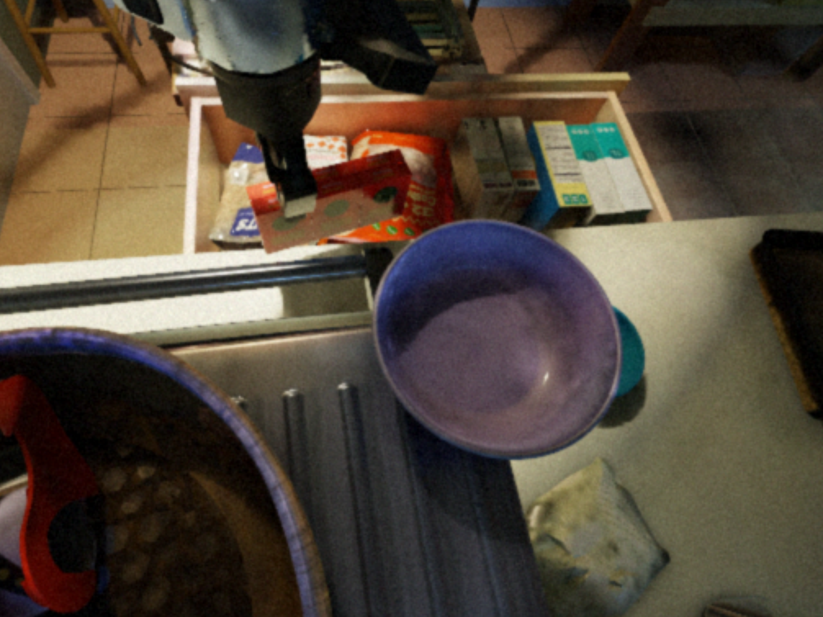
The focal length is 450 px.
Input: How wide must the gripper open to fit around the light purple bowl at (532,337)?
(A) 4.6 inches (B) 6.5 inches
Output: (A) 4.6 inches
